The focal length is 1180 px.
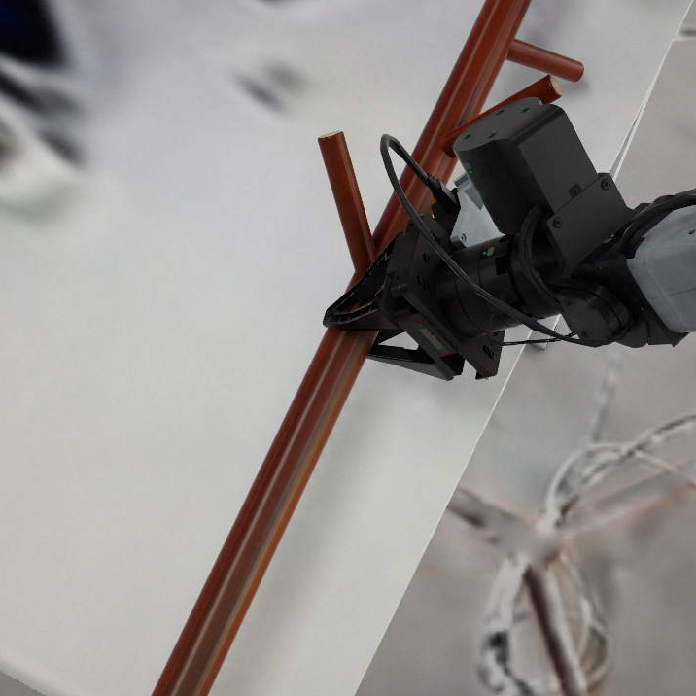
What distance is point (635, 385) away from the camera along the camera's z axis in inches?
66.34

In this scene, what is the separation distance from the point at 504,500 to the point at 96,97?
0.863 meters

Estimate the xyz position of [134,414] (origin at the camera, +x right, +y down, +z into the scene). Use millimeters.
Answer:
(-157, 49, 874)

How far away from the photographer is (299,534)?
2.742ft

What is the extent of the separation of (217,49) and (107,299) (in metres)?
0.250

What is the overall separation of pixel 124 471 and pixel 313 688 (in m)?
0.206

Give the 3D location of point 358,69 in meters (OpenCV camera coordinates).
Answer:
(0.009, -0.235, 1.002)

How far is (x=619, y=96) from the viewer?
0.989m

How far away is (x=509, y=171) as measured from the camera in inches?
26.20

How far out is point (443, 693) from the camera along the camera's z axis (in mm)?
1511

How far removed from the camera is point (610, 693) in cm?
150.9

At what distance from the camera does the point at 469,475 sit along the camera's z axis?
1631 millimetres

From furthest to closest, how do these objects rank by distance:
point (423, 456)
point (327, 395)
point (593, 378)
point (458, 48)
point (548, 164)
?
point (593, 378) → point (458, 48) → point (423, 456) → point (327, 395) → point (548, 164)

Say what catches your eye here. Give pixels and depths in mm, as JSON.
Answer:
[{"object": "brown wooden coat rack", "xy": [191, 670], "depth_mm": 716}]

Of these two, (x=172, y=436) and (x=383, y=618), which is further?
(x=172, y=436)

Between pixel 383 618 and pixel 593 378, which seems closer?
pixel 383 618

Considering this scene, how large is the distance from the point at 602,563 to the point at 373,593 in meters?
0.834

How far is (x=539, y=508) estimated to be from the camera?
1.611 meters
